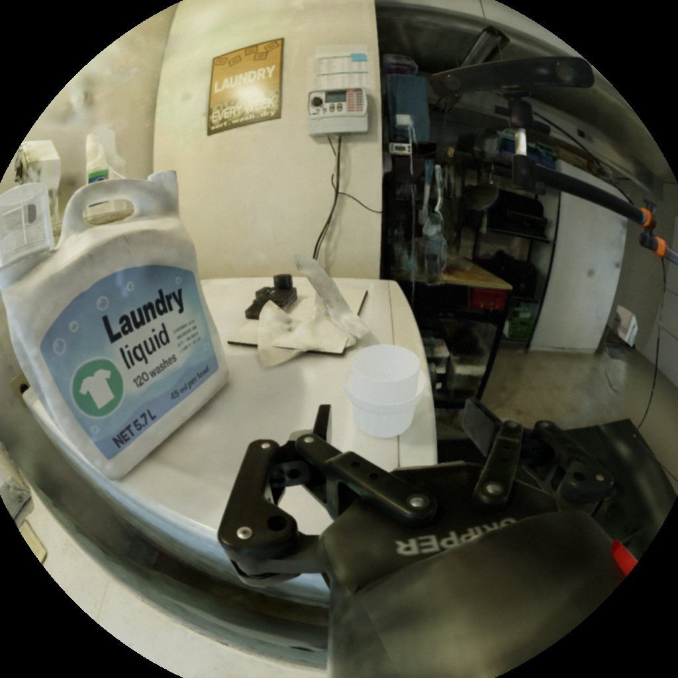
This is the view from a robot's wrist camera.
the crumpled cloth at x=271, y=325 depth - 15.1 inches
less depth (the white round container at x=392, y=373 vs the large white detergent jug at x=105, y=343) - the large white detergent jug
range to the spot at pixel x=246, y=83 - 20.8 inches
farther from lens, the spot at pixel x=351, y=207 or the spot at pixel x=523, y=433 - the spot at pixel x=351, y=207
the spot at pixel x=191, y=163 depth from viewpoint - 27.0 inches
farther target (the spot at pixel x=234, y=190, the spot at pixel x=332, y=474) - the spot at pixel x=234, y=190
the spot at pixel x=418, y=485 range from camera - 3.0 inches
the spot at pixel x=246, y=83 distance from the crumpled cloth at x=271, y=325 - 35.4 inches
